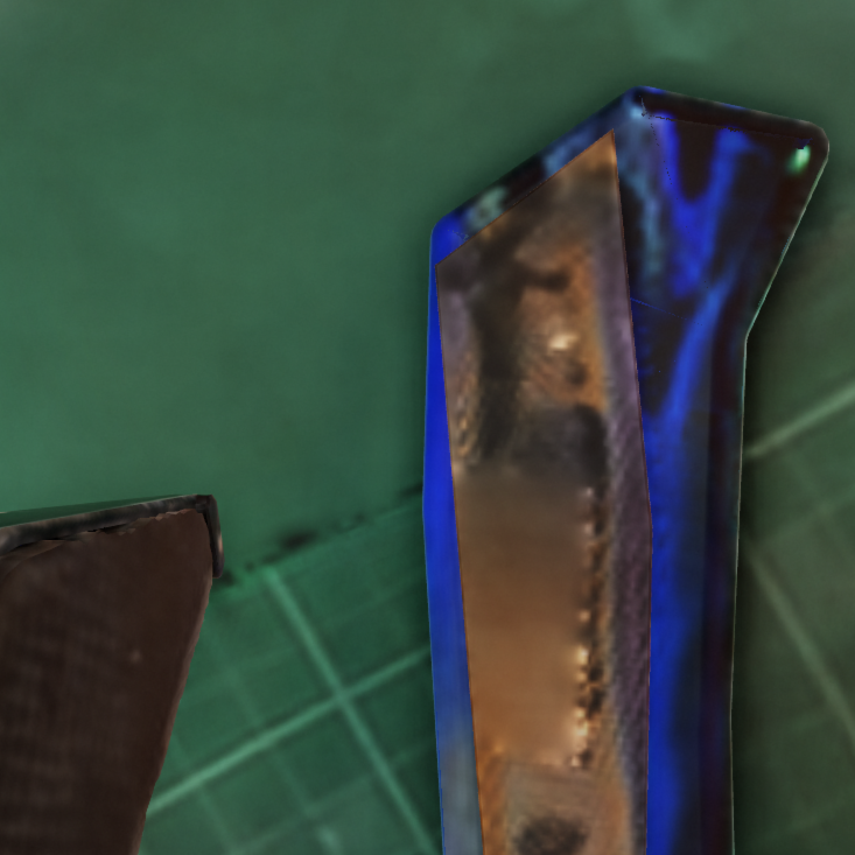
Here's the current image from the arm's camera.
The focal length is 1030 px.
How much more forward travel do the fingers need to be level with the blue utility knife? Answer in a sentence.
The forward offset of the blue utility knife from the gripper's fingertips along the gripper's axis is 2.6 cm.
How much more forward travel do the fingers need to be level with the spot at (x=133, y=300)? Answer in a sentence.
The forward offset of the spot at (x=133, y=300) from the gripper's fingertips along the gripper's axis is 4.4 cm.
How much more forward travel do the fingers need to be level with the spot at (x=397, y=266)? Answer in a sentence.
The forward offset of the spot at (x=397, y=266) from the gripper's fingertips along the gripper's axis is 4.5 cm.
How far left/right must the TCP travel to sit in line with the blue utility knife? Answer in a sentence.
With respect to the gripper tips, the lateral displacement of the blue utility knife is 0.7 cm to the right.
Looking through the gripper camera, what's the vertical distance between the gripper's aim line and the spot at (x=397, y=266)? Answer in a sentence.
To bring the jaws onto the spot at (x=397, y=266) vertically in the wrist view, the gripper should travel 0.8 cm up.
